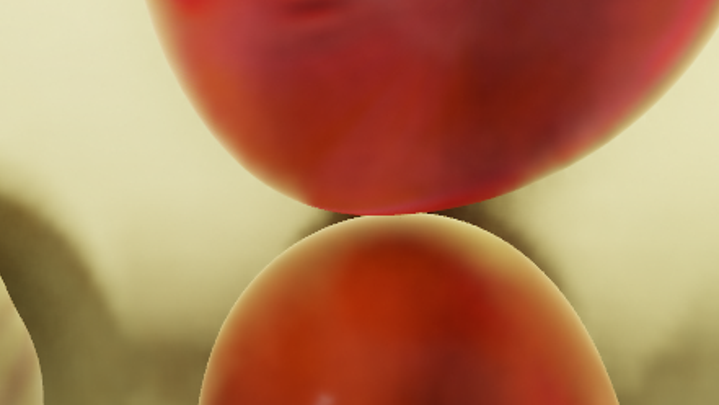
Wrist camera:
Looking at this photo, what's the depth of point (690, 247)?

Around 12.9 centimetres

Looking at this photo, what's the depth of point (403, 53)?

Around 6.3 centimetres

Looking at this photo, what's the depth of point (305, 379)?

Around 8.7 centimetres

